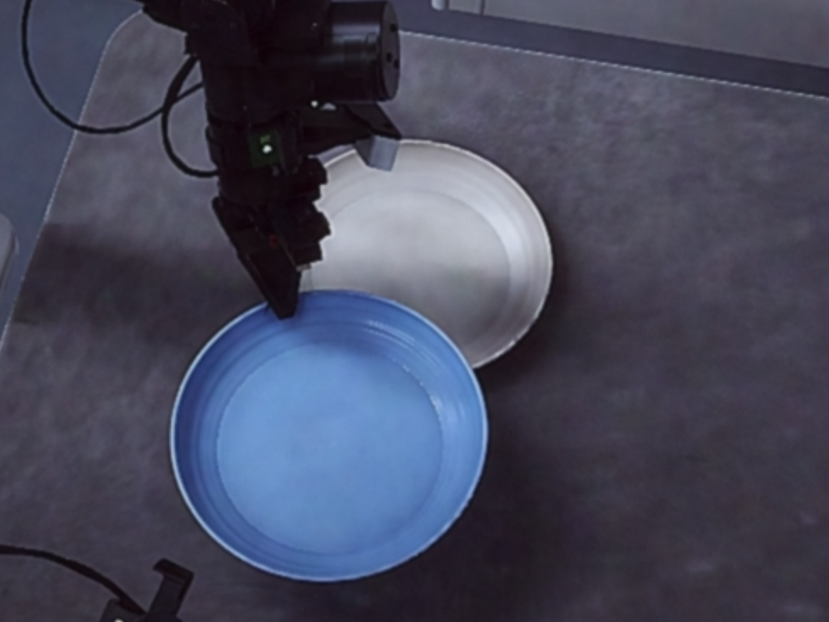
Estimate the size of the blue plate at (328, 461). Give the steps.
Physical span ≈ 20.0 cm
Edge pixels: (169, 435), (487, 435)
Apparent span = 487 - 169 = 318 px
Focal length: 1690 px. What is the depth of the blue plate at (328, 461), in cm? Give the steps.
Depth = focal length · physical span / apparent span = 1690 · 20.0 / 318 = 106.3 cm
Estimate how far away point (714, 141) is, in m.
1.298
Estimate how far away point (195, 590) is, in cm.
109.3
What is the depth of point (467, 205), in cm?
125.6
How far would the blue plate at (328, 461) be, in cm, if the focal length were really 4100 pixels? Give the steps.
Depth = focal length · physical span / apparent span = 4100 · 20.0 / 318 = 257.9 cm
